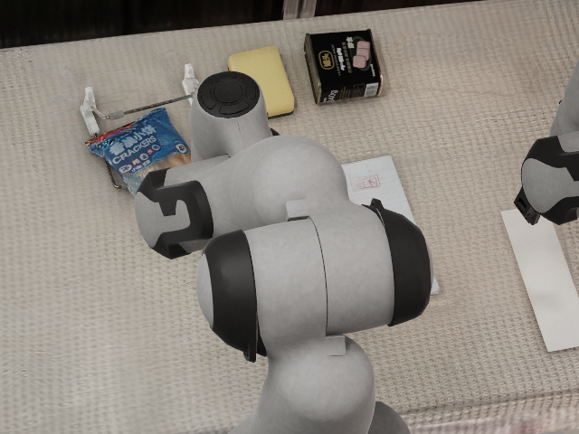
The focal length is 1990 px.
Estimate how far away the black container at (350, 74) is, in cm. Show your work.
Real size ≈ 10.1 cm
Edges: (307, 69), (377, 59)
Size in the image = √((377 - 307)² + (69 - 59)²) = 71 px
Depth = focal length · real size / size in the image = 1990 · 10.1 / 71 = 283.1 cm
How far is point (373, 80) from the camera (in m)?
2.672
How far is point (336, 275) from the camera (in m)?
1.787
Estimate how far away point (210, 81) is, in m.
2.196
